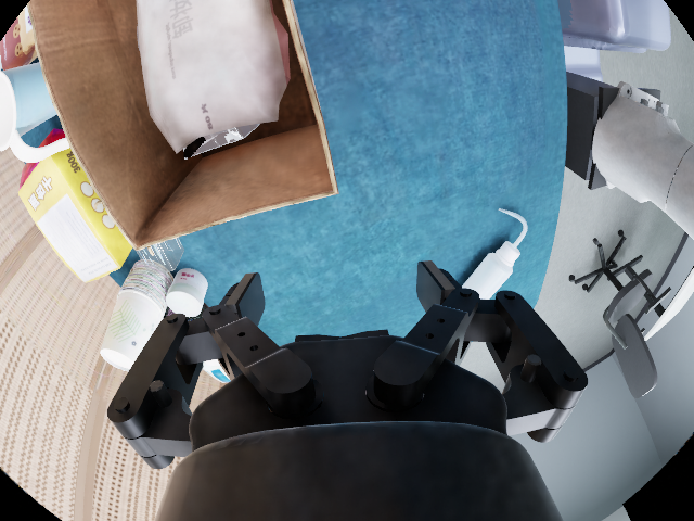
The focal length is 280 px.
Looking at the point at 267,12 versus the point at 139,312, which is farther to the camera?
the point at 139,312

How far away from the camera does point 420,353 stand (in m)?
0.066

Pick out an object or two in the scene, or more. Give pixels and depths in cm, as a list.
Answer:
- small white jar (184, 277): 33.4 cm
- white squeeze bottle (496, 268): 36.8 cm

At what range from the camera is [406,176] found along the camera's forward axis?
30.3 cm

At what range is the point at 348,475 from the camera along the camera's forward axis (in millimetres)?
23

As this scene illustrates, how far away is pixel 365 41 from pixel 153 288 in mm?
374

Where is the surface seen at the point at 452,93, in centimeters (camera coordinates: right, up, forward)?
(10.9, 17.2, 24.3)

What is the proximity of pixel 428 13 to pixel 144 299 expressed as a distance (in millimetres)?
447

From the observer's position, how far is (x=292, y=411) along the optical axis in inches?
2.29

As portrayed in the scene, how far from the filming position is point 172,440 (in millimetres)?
54

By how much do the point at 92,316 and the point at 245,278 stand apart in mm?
1087

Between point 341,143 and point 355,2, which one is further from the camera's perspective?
point 341,143

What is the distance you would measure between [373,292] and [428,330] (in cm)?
34.6

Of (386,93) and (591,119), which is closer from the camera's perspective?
(386,93)

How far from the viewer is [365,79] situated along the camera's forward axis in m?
0.230

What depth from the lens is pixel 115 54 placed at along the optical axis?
11.3 centimetres

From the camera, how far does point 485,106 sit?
0.252 m

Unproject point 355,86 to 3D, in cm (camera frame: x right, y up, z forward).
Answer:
(0.8, 16.5, 23.3)
